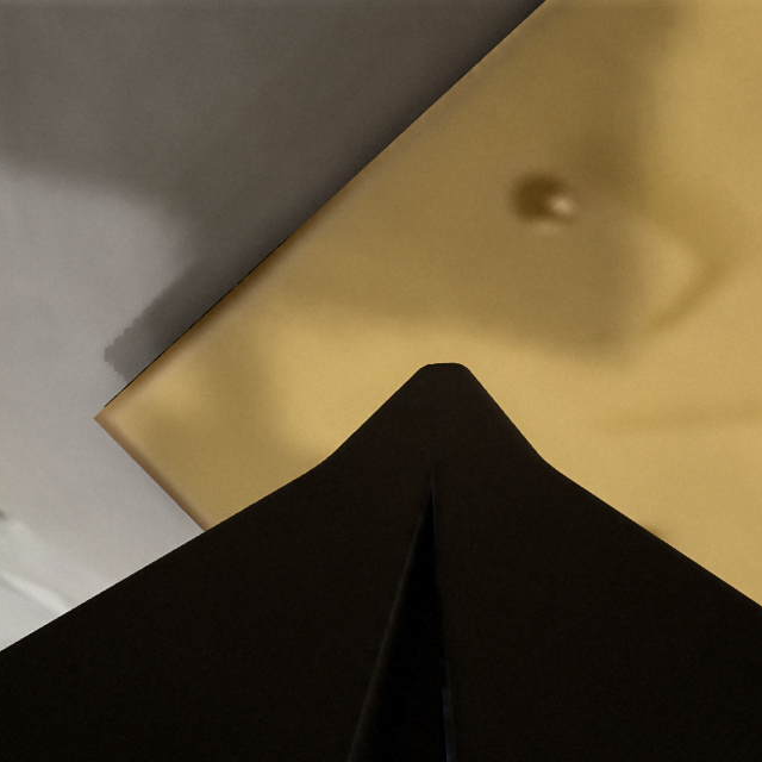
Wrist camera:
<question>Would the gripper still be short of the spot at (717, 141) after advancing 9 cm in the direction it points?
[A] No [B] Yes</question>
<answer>A</answer>
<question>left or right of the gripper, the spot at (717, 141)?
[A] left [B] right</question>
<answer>B</answer>
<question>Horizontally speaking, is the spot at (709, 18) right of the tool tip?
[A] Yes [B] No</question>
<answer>A</answer>
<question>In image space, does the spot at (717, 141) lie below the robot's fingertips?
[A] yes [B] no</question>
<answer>B</answer>
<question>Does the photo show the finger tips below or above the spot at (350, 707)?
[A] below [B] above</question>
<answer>B</answer>
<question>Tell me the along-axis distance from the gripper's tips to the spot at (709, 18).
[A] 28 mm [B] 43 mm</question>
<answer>B</answer>
